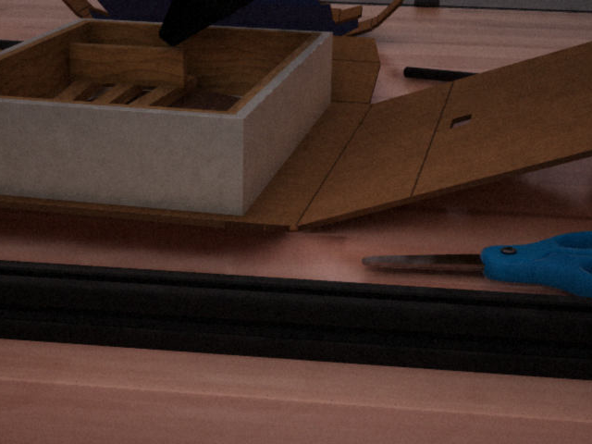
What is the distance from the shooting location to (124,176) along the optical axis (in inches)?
18.76

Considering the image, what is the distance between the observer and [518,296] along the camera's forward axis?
354mm

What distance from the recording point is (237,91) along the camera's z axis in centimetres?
66.2

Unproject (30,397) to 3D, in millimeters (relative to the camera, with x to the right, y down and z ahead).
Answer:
(-80, 53, 340)

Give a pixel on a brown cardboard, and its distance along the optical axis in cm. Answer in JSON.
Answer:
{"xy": [330, 173], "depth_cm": 53.0}

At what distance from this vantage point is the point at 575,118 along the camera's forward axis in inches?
18.80

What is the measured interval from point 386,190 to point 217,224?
0.339ft

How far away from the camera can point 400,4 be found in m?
0.85

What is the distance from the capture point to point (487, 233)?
1.531 ft

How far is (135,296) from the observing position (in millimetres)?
352

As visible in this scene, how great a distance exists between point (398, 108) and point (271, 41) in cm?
8.5

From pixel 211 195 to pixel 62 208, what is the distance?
8.6 cm

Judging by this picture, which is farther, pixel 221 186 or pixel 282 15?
pixel 282 15

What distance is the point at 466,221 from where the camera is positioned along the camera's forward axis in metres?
0.48

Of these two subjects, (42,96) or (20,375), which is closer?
(20,375)

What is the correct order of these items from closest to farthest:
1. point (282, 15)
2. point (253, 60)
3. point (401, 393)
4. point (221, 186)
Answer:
1. point (401, 393)
2. point (221, 186)
3. point (253, 60)
4. point (282, 15)

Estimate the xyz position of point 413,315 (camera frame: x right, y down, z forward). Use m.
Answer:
(0.036, 0.029, 0.343)

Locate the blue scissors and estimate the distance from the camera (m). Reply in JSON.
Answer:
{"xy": [581, 269], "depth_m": 0.402}

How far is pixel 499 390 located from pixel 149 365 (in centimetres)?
10.7
